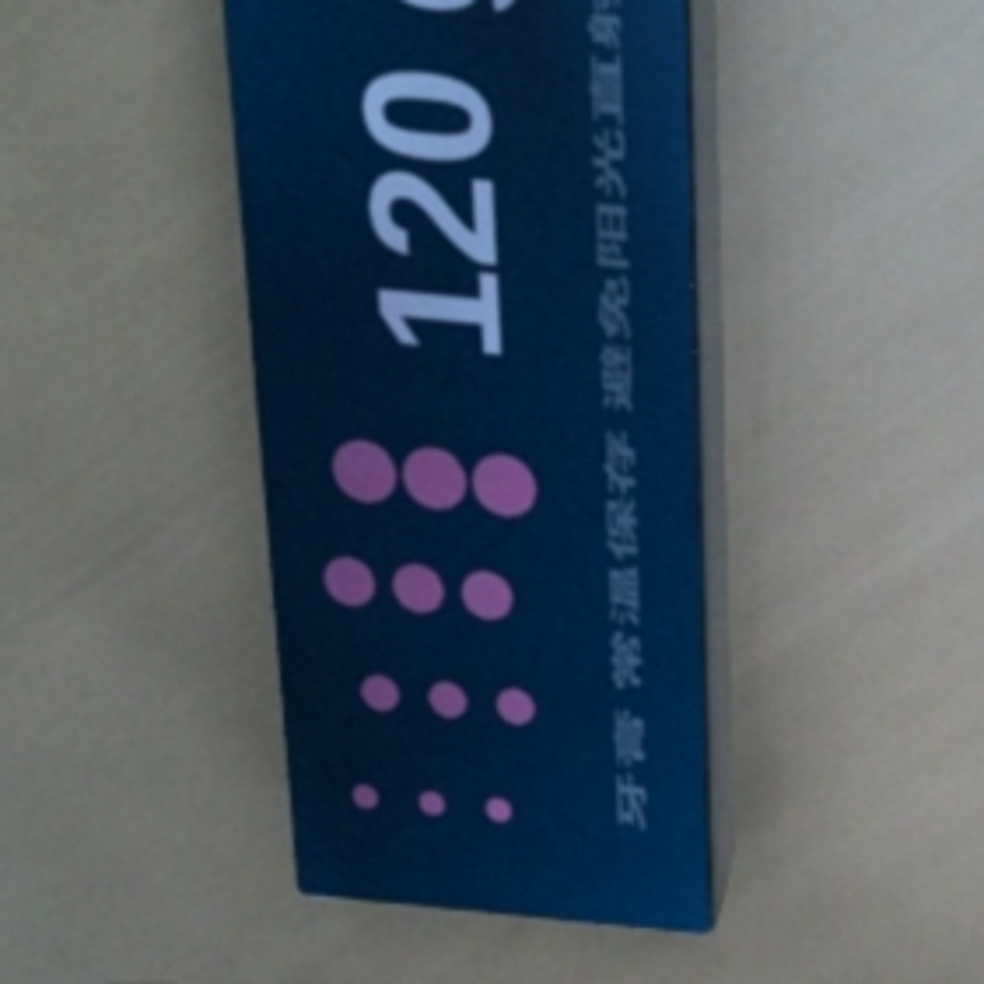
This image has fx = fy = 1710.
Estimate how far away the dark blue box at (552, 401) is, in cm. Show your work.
Actual size ≈ 6.0 cm
Opposite edges: (256, 408), (724, 398)
Apparent size = √((724 − 256)² + (408 − 398)²) = 468 px
Depth = focal length × actual size / apparent size = 1710 × 6.0 / 468 = 21.9 cm
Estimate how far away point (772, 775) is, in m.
0.27
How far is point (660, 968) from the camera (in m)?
0.27
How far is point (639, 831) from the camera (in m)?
0.23
